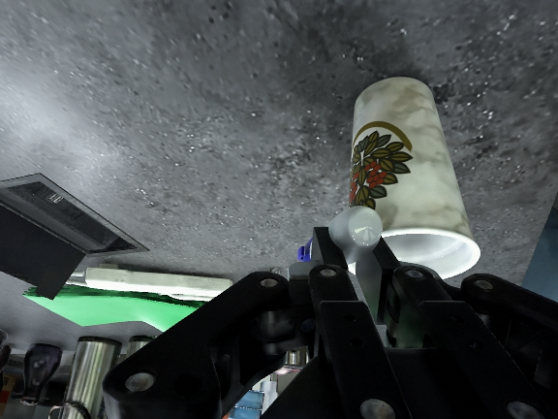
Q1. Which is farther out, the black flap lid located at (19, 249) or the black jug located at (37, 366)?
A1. black jug

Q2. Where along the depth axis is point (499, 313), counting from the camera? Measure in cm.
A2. 11.8

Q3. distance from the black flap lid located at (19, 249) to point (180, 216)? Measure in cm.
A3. 25.5

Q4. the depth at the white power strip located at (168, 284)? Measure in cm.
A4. 73.9

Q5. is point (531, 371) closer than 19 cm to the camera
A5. yes

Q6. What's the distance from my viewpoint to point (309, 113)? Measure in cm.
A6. 39.1

